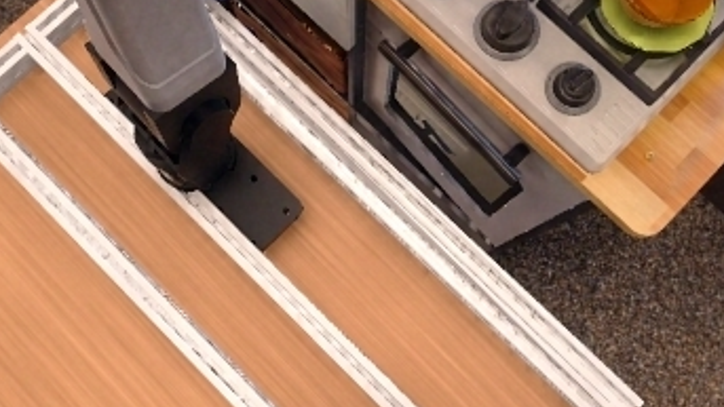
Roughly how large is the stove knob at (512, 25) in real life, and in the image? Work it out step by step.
Physical span ≈ 4.8 cm
Endpoints: (481, 29), (535, 23)
Span in pixels = √((535 − 481)² + (29 − 23)²) = 54 px
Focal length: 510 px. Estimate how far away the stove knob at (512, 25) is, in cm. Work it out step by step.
Depth = focal length × physical span ÷ span in pixels = 510 × 4.8 ÷ 54 = 45.3 cm
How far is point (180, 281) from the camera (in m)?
0.45
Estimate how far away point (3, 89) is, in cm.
46.2
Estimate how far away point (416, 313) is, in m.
0.44
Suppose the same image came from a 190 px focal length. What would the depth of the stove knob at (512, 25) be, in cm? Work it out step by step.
Depth = focal length × physical span ÷ span in pixels = 190 × 4.8 ÷ 54 = 16.9 cm
